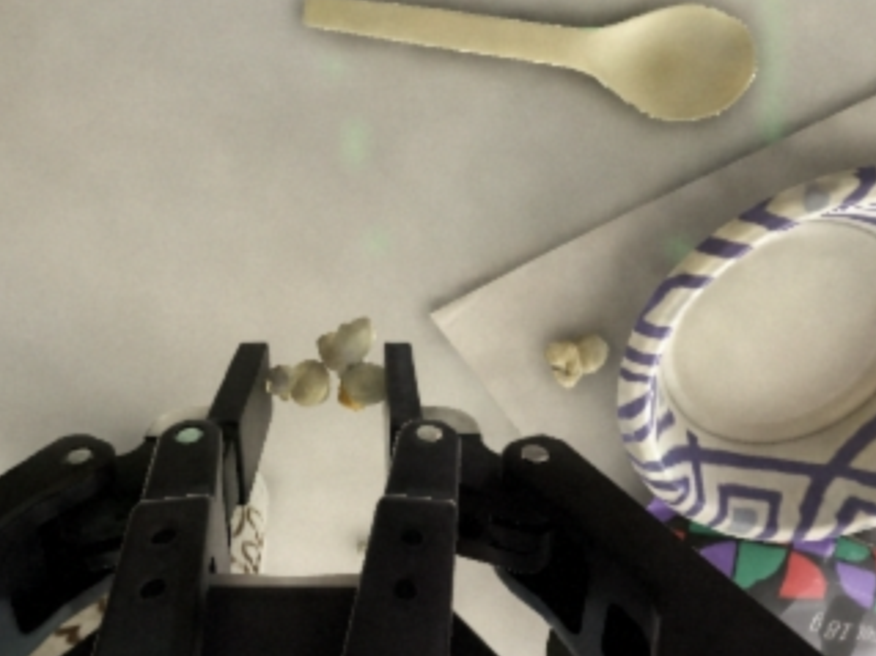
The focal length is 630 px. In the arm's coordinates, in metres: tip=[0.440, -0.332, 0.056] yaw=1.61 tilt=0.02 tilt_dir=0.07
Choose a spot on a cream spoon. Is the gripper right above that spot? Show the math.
Cream spoon: pixel (676, 53)
Going straight down, the gripper lands at: (340, 258)
Error right in the image ≈ 0.115 m
Error up in the image ≈ 0.075 m
Image right, in the arm's axes = (cos(yaw), sin(yaw)) = (cos(1.61), sin(1.61)) = (-0.039, 0.999)
Image up, in the arm's axes = (-sin(yaw), cos(yaw)) = (-0.999, -0.039)
Move = error right * image right + error up * image up = 0.115 * (-0.039, 0.999) + 0.075 * (-0.999, -0.039) = (-0.079, 0.112) m
Goal = tip + move = (0.440, -0.332) + (-0.079, 0.112) = (0.361, -0.220) m
Distance to move = sqrt((-0.079)^2 + 0.112^2) = 0.137 m
Lined up (within 0.02 m)? 0.137 >= 0.02, so no
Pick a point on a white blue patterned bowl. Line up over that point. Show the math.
White blue patterned bowl: pixel (784, 341)
Going straight down, the gripper lands at: (340, 258)
Error right in the image ≈ 0.179 m
Error up in the image ≈ -0.035 m
Image right, in the arm's axes = (cos(yaw), sin(yaw)) = (cos(1.61), sin(1.61)) = (-0.039, 0.999)
Image up, in the arm's axes = (-sin(yaw), cos(yaw)) = (-0.999, -0.039)
Move = error right * image right + error up * image up = 0.179 * (-0.039, 0.999) + (-0.035) * (-0.999, -0.039) = (0.028, 0.180) m
Goal = tip + move = (0.440, -0.332) + (0.028, 0.180) = (0.468, -0.152) m
Distance to move = sqrt(0.028^2 + 0.180^2) = 0.182 m
Lined up before the move (within 0.02 m)? 0.182 >= 0.02, so no
